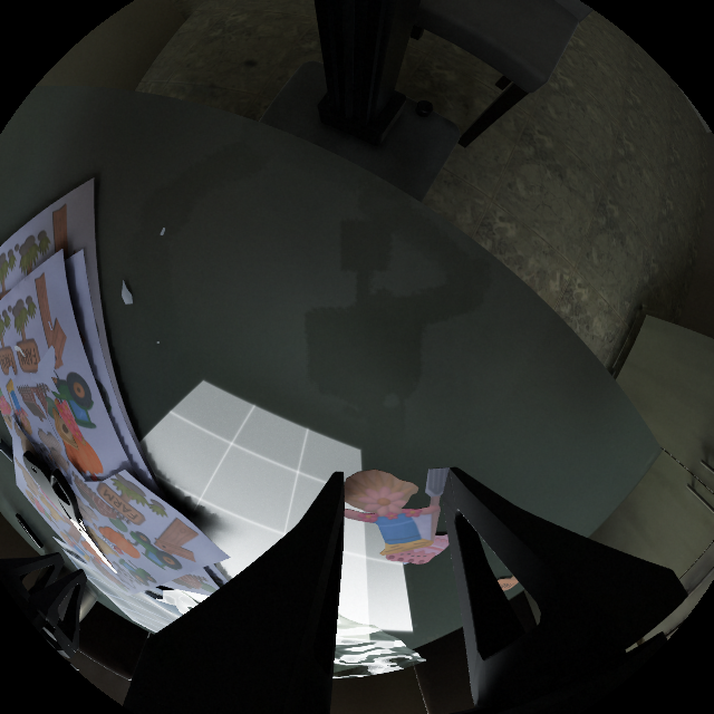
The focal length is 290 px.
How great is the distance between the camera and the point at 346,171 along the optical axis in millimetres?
93

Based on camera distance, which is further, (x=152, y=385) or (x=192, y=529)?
(x=192, y=529)

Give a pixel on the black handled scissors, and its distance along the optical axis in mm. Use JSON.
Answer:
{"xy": [67, 504], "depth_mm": 133}

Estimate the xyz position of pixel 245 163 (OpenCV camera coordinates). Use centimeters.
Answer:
(-4.3, -7.6, 9.0)

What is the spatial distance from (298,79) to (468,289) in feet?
2.58

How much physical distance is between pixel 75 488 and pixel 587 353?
361mm

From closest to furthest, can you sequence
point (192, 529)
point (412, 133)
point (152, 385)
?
point (152, 385) → point (192, 529) → point (412, 133)

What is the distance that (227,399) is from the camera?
4.78 inches

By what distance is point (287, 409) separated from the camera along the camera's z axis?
0.12 meters

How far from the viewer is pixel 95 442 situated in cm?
12.1

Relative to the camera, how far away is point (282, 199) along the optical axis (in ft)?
0.31

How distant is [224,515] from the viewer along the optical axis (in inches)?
5.80

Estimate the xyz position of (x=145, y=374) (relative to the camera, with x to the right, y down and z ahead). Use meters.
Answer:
(-0.104, 0.009, 0.117)

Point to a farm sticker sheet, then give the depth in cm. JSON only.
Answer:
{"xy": [153, 530], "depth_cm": 14.5}

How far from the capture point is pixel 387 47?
22.1 centimetres

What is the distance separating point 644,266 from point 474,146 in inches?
38.89

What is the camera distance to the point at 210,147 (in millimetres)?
86

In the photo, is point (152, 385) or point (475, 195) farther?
point (475, 195)

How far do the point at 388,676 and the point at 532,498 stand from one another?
1245 mm
